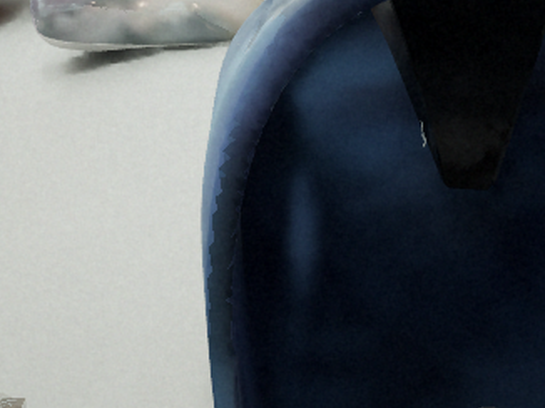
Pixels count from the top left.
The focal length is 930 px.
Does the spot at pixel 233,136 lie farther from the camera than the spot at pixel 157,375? no
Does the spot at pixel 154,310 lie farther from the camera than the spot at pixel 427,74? yes
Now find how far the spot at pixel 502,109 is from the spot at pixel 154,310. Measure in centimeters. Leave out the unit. 21.1
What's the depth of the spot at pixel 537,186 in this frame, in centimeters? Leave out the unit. 19.9
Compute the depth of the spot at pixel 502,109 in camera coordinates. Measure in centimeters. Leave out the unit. 18.5
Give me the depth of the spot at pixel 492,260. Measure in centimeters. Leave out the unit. 18.1
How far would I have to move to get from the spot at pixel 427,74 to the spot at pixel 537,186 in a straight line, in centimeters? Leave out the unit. 3.6
